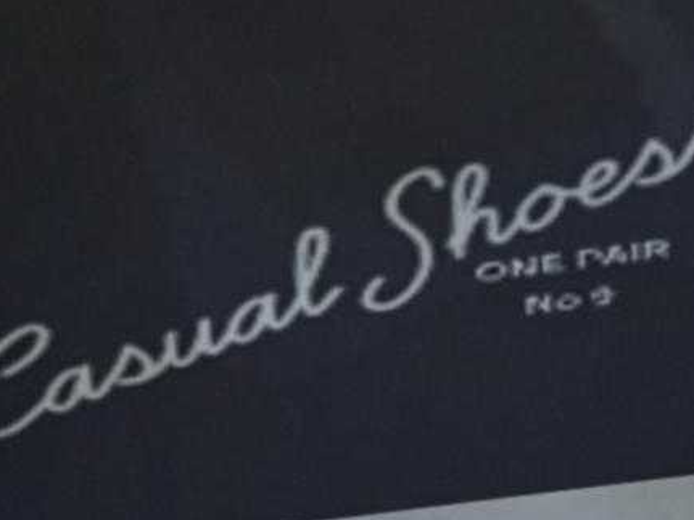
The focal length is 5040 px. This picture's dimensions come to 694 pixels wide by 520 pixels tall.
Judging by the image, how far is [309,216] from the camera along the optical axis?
496mm

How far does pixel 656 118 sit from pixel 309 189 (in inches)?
1.36

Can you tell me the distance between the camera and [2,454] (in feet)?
1.714

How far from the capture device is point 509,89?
1.590ft

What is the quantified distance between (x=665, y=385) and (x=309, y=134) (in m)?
0.060

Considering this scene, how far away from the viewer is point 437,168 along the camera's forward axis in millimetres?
493

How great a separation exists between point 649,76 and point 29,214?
2.43 inches

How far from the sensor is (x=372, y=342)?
1.687 ft

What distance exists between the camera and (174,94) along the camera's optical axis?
0.478m

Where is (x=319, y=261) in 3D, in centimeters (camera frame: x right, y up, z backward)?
(-0.3, 0.0, -50.2)

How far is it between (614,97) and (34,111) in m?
0.056

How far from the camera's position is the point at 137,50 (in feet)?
1.550

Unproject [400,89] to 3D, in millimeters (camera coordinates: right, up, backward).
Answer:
(5, 16, -482)

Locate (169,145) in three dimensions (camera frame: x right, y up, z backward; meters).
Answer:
(-0.017, 0.011, -0.484)

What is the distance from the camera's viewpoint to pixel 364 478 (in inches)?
21.00

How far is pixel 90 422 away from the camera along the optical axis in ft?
1.704
